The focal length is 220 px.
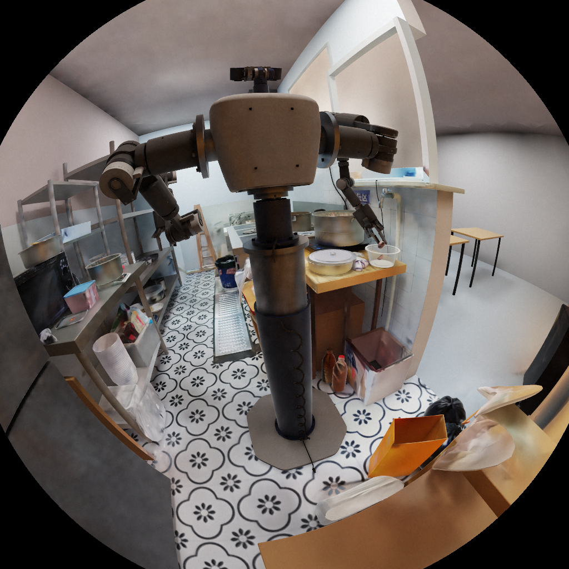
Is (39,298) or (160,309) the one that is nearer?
(39,298)

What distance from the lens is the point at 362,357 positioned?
105.5 cm

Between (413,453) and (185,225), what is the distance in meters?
1.183

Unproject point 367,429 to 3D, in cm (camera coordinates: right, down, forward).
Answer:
(43.7, 76.2, 91.5)

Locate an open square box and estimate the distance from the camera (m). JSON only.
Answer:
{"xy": [379, 367], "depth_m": 1.290}

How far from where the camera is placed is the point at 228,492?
0.651 m

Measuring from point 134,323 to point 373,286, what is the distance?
1599mm

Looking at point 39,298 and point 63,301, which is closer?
point 39,298

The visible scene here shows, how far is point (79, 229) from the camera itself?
86.7 centimetres

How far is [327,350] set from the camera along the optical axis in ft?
3.875

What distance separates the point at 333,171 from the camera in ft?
4.758

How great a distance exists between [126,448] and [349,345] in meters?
1.177

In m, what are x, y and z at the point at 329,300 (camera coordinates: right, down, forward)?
(0.276, 0.098, 1.323)

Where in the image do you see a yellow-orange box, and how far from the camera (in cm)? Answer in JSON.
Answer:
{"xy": [413, 445], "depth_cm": 48.8}

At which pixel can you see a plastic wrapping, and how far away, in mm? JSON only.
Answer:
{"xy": [149, 419], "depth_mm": 887}

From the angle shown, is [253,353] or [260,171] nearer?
[260,171]

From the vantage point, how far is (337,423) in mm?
962

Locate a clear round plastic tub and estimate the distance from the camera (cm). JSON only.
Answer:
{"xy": [383, 260], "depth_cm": 91.4}

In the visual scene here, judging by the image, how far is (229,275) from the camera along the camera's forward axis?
2.563 meters

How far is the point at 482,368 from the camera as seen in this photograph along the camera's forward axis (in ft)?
3.815

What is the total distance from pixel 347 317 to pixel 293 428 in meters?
0.658
